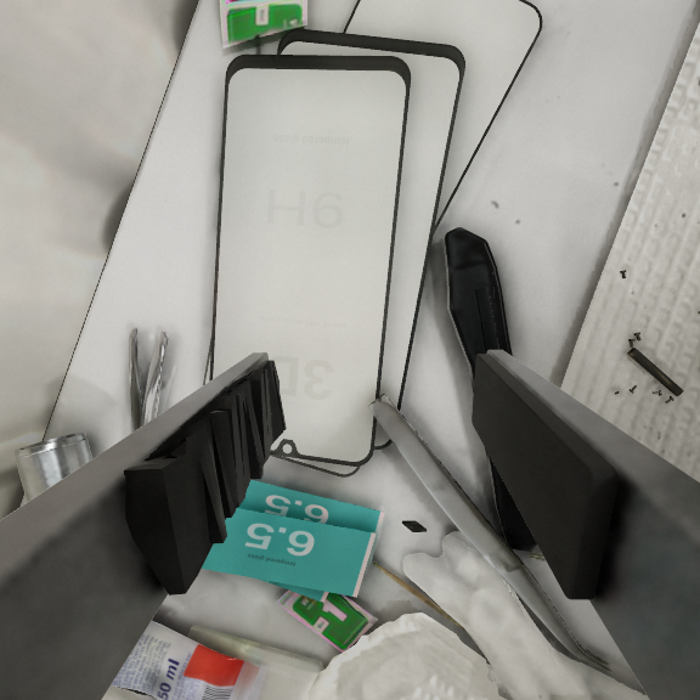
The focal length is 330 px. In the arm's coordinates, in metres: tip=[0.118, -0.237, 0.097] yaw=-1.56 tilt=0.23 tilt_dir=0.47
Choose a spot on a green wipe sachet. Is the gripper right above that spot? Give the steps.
Green wipe sachet: pixel (331, 617)
Where the gripper would land: (391, 367)
Error right in the picture ≈ -0.027 m
Error up in the picture ≈ -0.112 m
Picture right, in the arm's axes = (cos(yaw), sin(yaw)) = (cos(-1.56), sin(-1.56)) = (0.011, -1.000)
Picture up, in the arm's axes = (-sin(yaw), cos(yaw)) = (1.000, 0.011)
Move = error right × picture right + error up × picture up = -0.027 × (0.011, -1.000) + (-0.112) × (1.000, 0.011) = (-0.112, 0.026) m
New position = tip + move = (0.118, -0.237) + (-0.112, 0.026) = (0.006, -0.211) m
Length of the move = √((-0.112)² + 0.026²) = 0.115 m
Lined up (within 0.02 m)? 0.115 ≥ 0.02, so no
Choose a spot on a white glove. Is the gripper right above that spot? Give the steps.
White glove: pixel (459, 583)
Where the gripper would land: (391, 367)
Error right in the picture ≈ 0.027 m
Error up in the picture ≈ -0.086 m
Picture right, in the arm's axes = (cos(yaw), sin(yaw)) = (cos(-1.56), sin(-1.56)) = (0.011, -1.000)
Picture up, in the arm's axes = (-sin(yaw), cos(yaw)) = (1.000, 0.011)
Move = error right × picture right + error up × picture up = 0.027 × (0.011, -1.000) + (-0.086) × (1.000, 0.011) = (-0.086, -0.028) m
New position = tip + move = (0.118, -0.237) + (-0.086, -0.028) = (0.032, -0.265) m
Length of the move = √((-0.086)² + (-0.028)²) = 0.090 m
Lined up (within 0.02 m)? 0.090 ≥ 0.02, so no
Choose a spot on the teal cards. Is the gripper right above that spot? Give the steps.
Teal cards: pixel (345, 554)
Where the gripper would land: (391, 367)
Error right in the picture ≈ -0.019 m
Error up in the picture ≈ -0.079 m
Picture right, in the arm's axes = (cos(yaw), sin(yaw)) = (cos(-1.56), sin(-1.56)) = (0.011, -1.000)
Picture up, in the arm's axes = (-sin(yaw), cos(yaw)) = (1.000, 0.011)
Move = error right × picture right + error up × picture up = -0.019 × (0.011, -1.000) + (-0.079) × (1.000, 0.011) = (-0.079, 0.018) m
New position = tip + move = (0.118, -0.237) + (-0.079, 0.018) = (0.039, -0.219) m
Length of the move = √((-0.079)² + 0.018²) = 0.081 m
Lined up (within 0.02 m)? 0.081 ≥ 0.02, so no
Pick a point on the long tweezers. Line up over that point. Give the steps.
Long tweezers: pixel (467, 514)
Where the gripper would land: (391, 367)
Error right in the picture ≈ 0.029 m
Error up in the picture ≈ -0.056 m
Picture right, in the arm's axes = (cos(yaw), sin(yaw)) = (cos(-1.56), sin(-1.56)) = (0.011, -1.000)
Picture up, in the arm's axes = (-sin(yaw), cos(yaw)) = (1.000, 0.011)
Move = error right × picture right + error up × picture up = 0.029 × (0.011, -1.000) + (-0.056) × (1.000, 0.011) = (-0.056, -0.030) m
New position = tip + move = (0.118, -0.237) + (-0.056, -0.030) = (0.062, -0.267) m
Length of the move = √((-0.056)² + (-0.030)²) = 0.064 m
Already lined up (within 0.02 m)? 0.064 ≥ 0.02, so no
